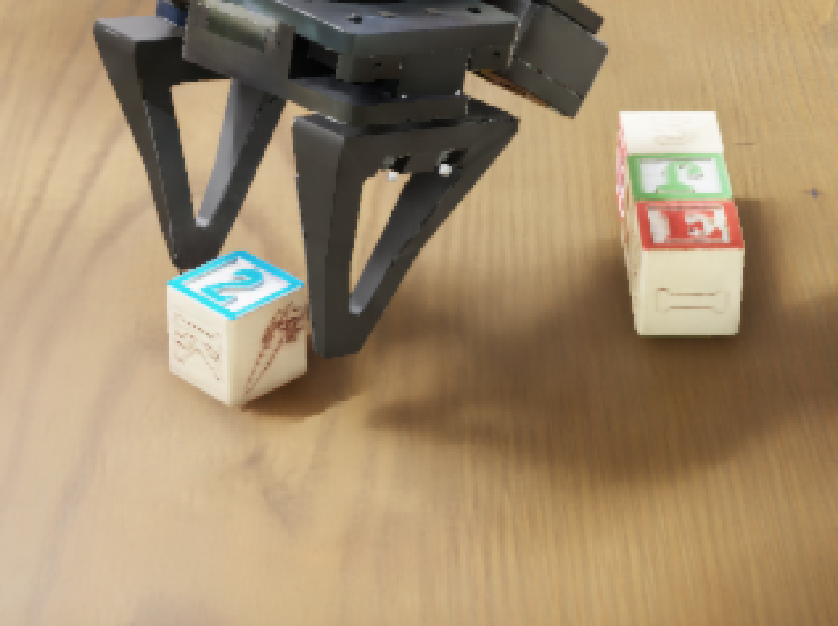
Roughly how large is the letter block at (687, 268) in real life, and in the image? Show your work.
Real size ≈ 4.1 cm
Opposite edges: (687, 201), (687, 334)
Size in the image = 334 − 201 = 133 px
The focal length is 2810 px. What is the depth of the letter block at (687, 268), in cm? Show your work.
Depth = focal length × real size ÷ size in the image = 2810 × 4.1 ÷ 133 = 86.6 cm
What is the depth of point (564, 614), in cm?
72.6
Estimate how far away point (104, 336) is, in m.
0.85
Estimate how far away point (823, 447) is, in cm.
78.7
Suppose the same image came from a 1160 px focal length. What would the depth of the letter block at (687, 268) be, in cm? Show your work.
Depth = focal length × real size ÷ size in the image = 1160 × 4.1 ÷ 133 = 35.8 cm
